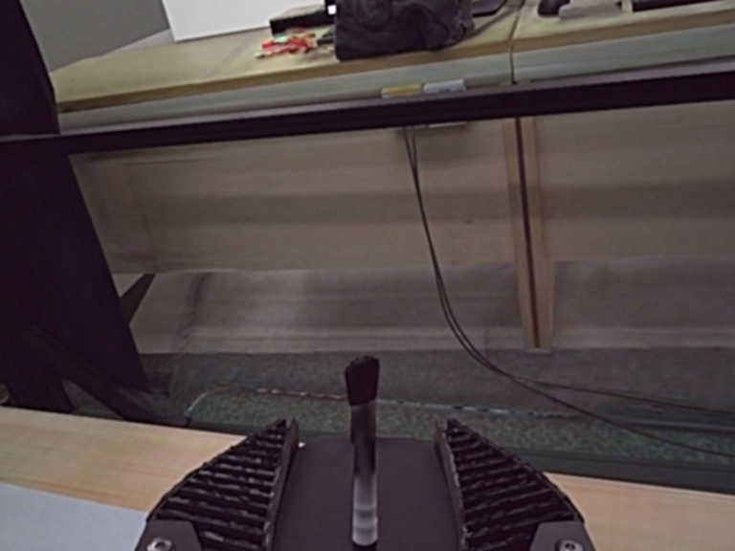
* **real distance point (231, 479) to point (4, 481):** 0.5 m
* **farther from camera (point (90, 295) vs point (683, 77)):** point (90, 295)
* **distance point (488, 14) to point (683, 77):** 0.7 m
* **point (4, 58) depth value:** 1.2 m
* **farther one between point (82, 262) and point (4, 481):** point (82, 262)
* **point (488, 14) z distance from camera:** 1.5 m
* **est. distance point (90, 295) to point (4, 58):** 0.5 m
